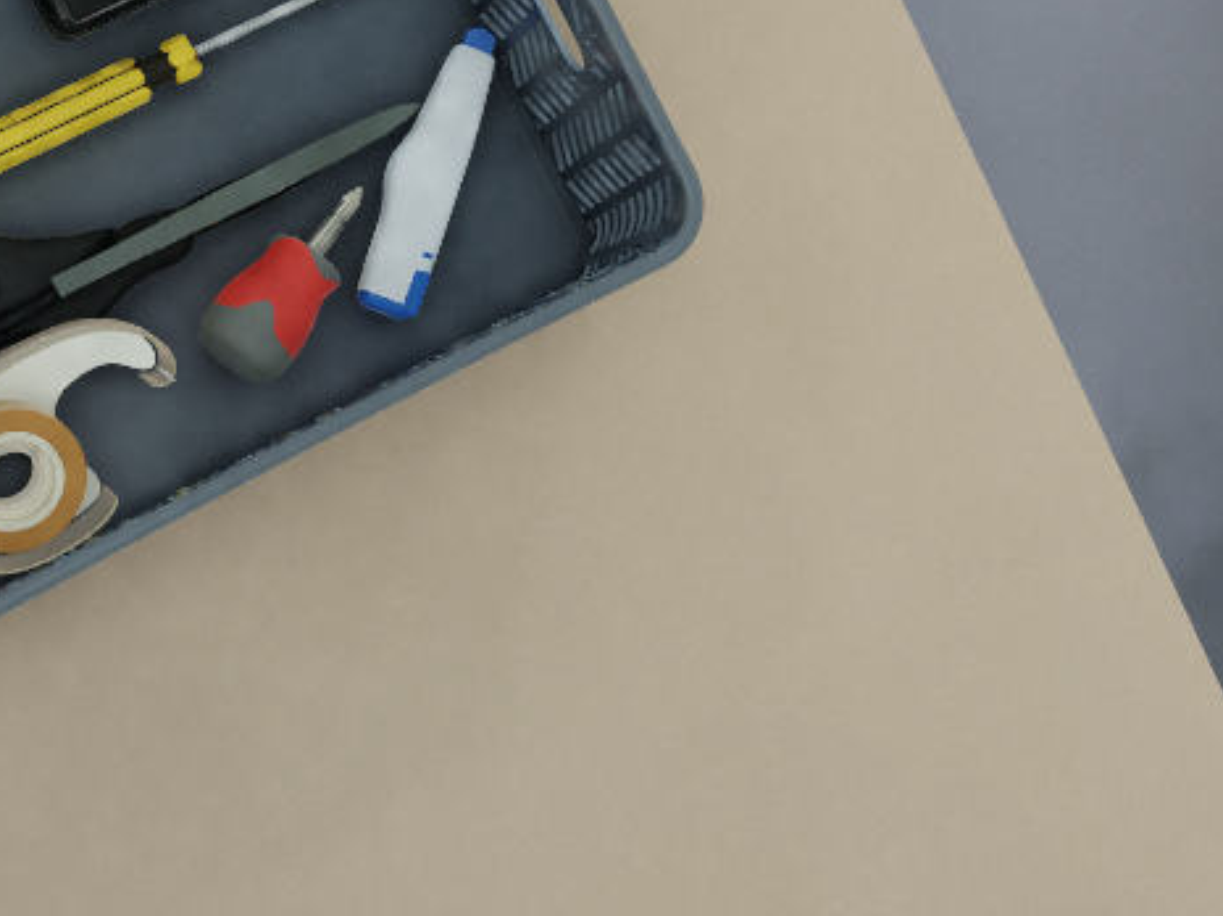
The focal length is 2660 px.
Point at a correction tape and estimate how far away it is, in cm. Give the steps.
Pixel: (443, 146)
Edges: (379, 312), (471, 29)
Span in the image = √((471 − 379)² + (312 − 29)²) = 298 px
True span ≈ 10.8 cm
Distance from the camera = focal length × true span ÷ span in the image = 2660 × 10.8 ÷ 298 = 96.4 cm
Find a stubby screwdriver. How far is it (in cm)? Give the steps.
Pixel: (259, 298)
Edges: (225, 365), (362, 193)
Span in the image = √((362 − 225)² + (365 − 193)²) = 220 px
True span ≈ 7.8 cm
Distance from the camera = focal length × true span ÷ span in the image = 2660 × 7.8 ÷ 220 = 94.3 cm
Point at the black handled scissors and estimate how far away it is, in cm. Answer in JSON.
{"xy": [24, 267], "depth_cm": 89.6}
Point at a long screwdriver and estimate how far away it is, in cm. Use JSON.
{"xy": [122, 77], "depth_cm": 91.0}
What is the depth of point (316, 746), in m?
0.925
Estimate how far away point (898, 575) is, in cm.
100.3
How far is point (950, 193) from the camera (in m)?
1.030
